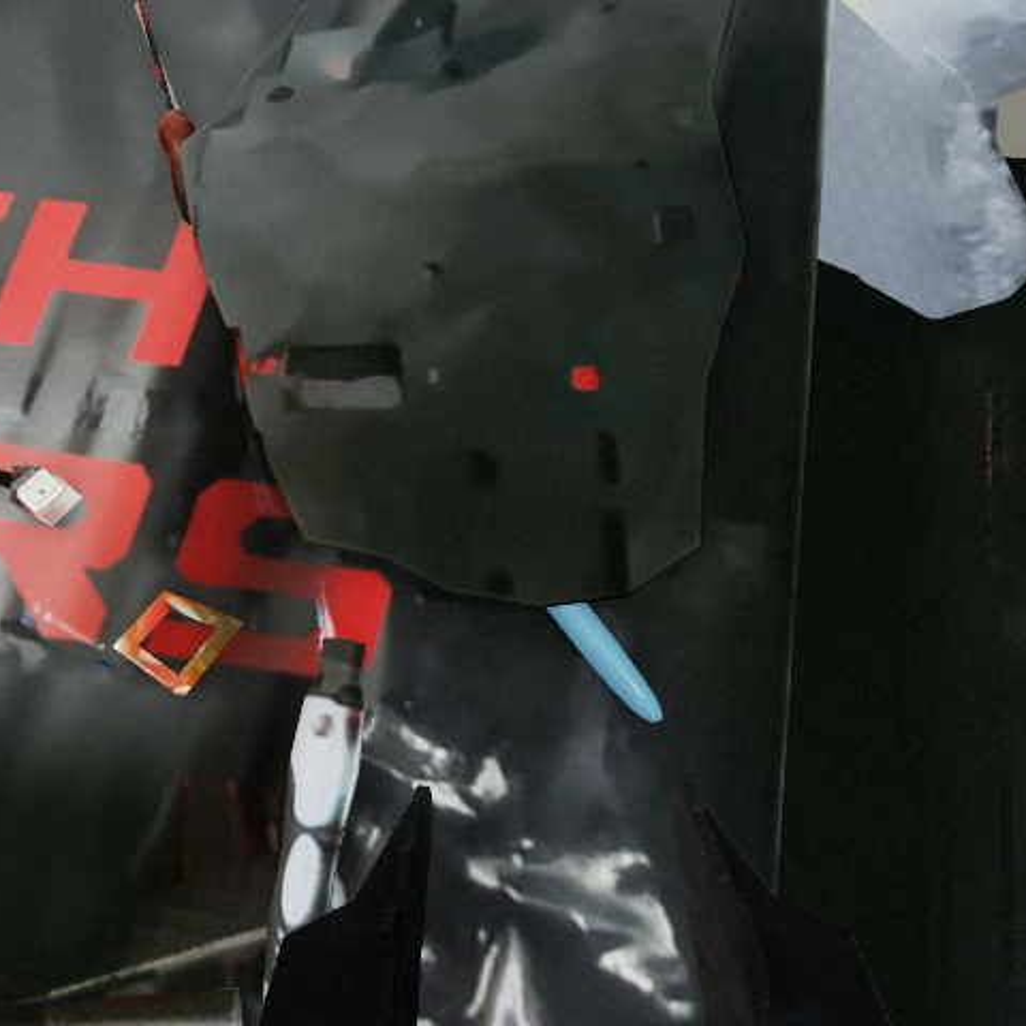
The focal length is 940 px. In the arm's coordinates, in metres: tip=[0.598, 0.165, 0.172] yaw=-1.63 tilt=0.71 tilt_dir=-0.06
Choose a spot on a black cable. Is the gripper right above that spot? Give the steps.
Black cable: at (41, 488)
Where the gripper would land: (537, 809)
Gap right in the picture ≈ -0.131 m
Gap up in the picture ≈ 0.081 m
Picture right, in the arm's axes = (cos(yaw), sin(yaw)) = (cos(-1.63), sin(-1.63)) = (-0.059, -0.998)
Picture up, in the arm's axes = (-sin(yaw), cos(yaw)) = (0.998, -0.059)
Move = gap right * picture right + gap up * picture up = -0.131 * (-0.059, -0.998) + 0.081 * (0.998, -0.059) = (0.089, 0.126) m
New position = tip + move = (0.598, 0.165) + (0.089, 0.126) = (0.687, 0.291) m
Distance to move = sqrt(0.089^2 + 0.126^2) = 0.154 m
Lined up (within 0.02 m)? 0.154 >= 0.02, so no
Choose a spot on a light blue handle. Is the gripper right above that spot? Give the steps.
Light blue handle: at (608, 661)
Where the gripper would land: (537, 809)
Gap right in the picture ≈ 0.017 m
Gap up in the picture ≈ 0.033 m
Picture right, in the arm's axes = (cos(yaw), sin(yaw)) = (cos(-1.63), sin(-1.63)) = (-0.059, -0.998)
Picture up, in the arm's axes = (-sin(yaw), cos(yaw)) = (0.998, -0.059)
Move = gap right * picture right + gap up * picture up = 0.017 * (-0.059, -0.998) + 0.033 * (0.998, -0.059) = (0.032, -0.019) m
New position = tip + move = (0.598, 0.165) + (0.032, -0.019) = (0.630, 0.146) m
Distance to move = sqrt(0.032^2 + (-0.019)^2) = 0.037 m
Lined up (within 0.02 m)? 0.037 >= 0.02, so no
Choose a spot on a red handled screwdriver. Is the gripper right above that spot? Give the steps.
Red handled screwdriver: at (169, 122)
Where the gripper would land: (537, 809)
Gap right in the picture ≈ -0.110 m
Gap up in the picture ≈ 0.198 m
Picture right, in the arm's axes = (cos(yaw), sin(yaw)) = (cos(-1.63), sin(-1.63)) = (-0.059, -0.998)
Picture up, in the arm's axes = (-sin(yaw), cos(yaw)) = (0.998, -0.059)
Move = gap right * picture right + gap up * picture up = -0.110 * (-0.059, -0.998) + 0.198 * (0.998, -0.059) = (0.204, 0.098) m
New position = tip + move = (0.598, 0.165) + (0.204, 0.098) = (0.802, 0.263) m
Distance to move = sqrt(0.204^2 + 0.098^2) = 0.226 m
Lined up (within 0.02 m)? 0.226 >= 0.02, so no
